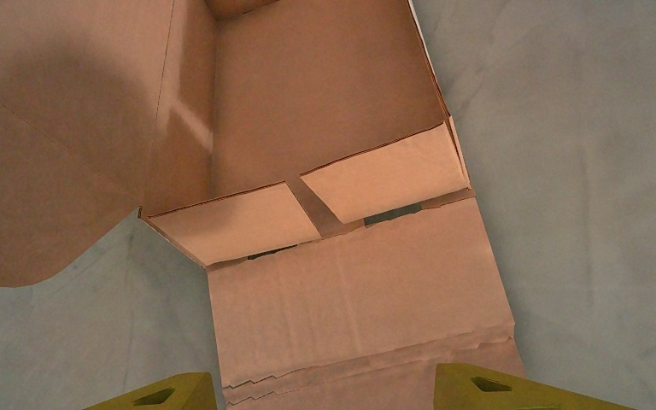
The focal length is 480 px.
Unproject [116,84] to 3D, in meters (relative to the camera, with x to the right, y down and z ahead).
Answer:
(-0.067, -0.038, 0.154)

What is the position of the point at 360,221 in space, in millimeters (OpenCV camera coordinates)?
(11, 6, 165)

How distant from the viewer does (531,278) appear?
0.16 meters

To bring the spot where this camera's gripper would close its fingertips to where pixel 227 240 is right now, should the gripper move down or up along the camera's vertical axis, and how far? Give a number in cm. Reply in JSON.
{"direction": "up", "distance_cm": 2.5}

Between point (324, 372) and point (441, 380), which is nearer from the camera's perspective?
point (441, 380)

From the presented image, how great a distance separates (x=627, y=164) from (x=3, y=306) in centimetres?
27.2

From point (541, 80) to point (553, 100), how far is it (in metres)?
0.01

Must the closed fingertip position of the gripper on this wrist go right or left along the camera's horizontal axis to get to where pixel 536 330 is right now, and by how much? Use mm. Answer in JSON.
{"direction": "right", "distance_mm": 65}

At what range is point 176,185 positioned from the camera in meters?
0.17

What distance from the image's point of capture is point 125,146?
0.492 ft

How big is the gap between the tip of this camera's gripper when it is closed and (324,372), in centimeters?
6.2

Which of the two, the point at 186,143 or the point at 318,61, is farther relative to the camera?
the point at 318,61

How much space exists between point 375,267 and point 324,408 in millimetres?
47

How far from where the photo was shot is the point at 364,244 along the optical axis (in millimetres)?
162

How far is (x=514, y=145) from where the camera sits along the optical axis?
0.18 meters

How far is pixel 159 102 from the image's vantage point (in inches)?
6.88

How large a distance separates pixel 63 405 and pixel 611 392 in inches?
7.88

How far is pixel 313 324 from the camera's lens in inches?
6.34

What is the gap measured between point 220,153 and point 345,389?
0.363ft

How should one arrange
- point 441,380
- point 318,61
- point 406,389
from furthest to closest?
point 318,61 > point 406,389 > point 441,380

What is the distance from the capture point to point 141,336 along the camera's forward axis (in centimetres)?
19.8

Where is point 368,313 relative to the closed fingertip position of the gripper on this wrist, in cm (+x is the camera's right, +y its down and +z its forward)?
(1.4, -0.2, 6.0)

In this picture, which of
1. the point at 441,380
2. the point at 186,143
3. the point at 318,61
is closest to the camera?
the point at 441,380

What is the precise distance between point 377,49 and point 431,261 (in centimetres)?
9.9

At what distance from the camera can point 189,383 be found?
0.09 metres

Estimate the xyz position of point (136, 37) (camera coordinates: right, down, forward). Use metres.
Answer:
(-0.068, -0.060, 0.172)

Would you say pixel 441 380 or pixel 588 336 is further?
pixel 588 336
